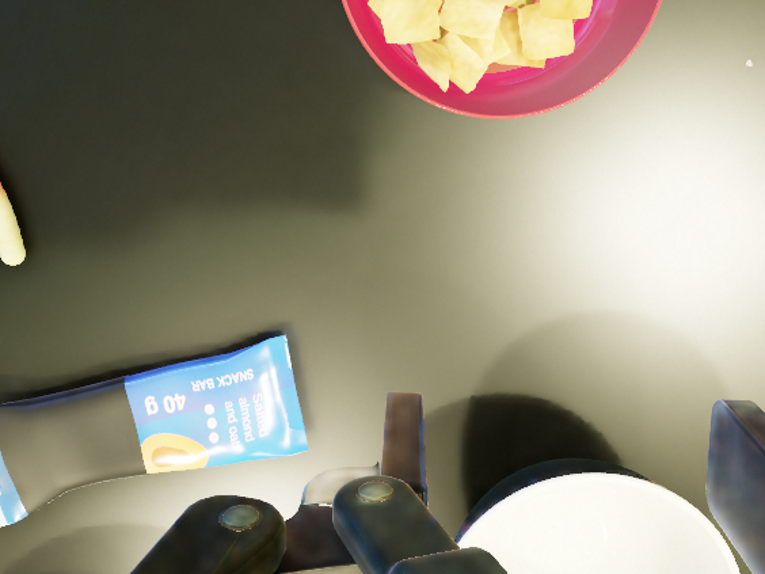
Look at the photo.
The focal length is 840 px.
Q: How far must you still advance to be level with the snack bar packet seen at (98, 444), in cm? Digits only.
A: 16.7
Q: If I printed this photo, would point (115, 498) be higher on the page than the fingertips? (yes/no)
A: No
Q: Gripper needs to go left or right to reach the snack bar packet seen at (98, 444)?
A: left
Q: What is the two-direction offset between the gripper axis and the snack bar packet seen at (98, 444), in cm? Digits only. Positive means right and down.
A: (-16.1, 8.6)
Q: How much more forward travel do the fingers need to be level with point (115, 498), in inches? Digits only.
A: 7.1
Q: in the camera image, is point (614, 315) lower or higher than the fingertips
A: Higher
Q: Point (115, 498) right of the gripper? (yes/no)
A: No
